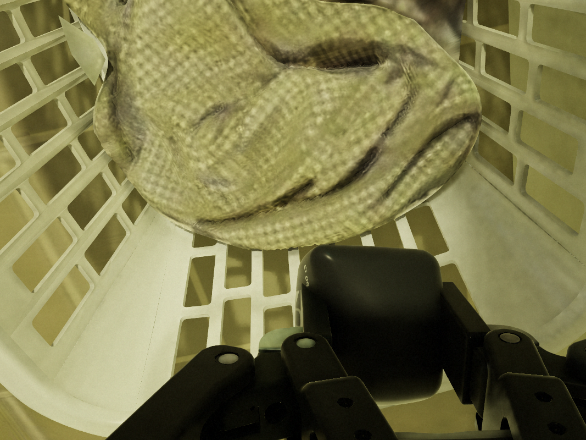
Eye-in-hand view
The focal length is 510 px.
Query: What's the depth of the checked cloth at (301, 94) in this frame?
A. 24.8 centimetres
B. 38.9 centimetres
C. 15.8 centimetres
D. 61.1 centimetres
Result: B
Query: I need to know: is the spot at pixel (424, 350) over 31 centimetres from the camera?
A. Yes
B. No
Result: B
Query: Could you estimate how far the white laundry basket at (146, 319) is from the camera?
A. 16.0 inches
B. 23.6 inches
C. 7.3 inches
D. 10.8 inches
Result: A
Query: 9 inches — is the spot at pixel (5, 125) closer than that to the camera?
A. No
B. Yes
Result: A
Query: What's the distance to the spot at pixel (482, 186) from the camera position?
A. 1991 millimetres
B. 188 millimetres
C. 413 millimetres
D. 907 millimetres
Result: C
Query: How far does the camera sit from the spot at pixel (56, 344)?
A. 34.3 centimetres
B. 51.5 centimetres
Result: A
